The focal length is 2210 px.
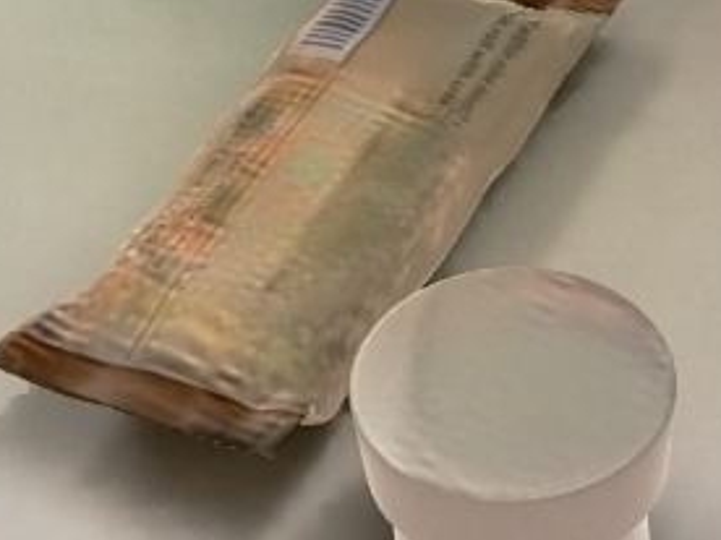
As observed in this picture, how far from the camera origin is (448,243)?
19.66 inches

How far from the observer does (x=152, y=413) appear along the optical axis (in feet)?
1.453

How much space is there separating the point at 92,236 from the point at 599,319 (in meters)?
0.157

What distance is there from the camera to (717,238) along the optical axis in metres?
0.509

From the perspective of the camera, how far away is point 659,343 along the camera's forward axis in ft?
1.345

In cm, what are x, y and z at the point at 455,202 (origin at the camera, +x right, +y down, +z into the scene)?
(2.1, -1.5, 49.7)

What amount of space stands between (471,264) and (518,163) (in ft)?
0.121

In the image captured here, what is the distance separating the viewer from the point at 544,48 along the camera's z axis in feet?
1.726

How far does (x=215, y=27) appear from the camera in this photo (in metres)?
0.584

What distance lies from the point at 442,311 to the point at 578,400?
0.113 ft

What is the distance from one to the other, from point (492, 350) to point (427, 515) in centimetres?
3.5

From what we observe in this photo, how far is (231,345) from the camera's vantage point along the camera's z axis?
454 millimetres

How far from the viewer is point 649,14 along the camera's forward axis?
57.2 centimetres

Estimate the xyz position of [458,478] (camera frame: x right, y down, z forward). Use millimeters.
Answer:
(17, 36, 390)
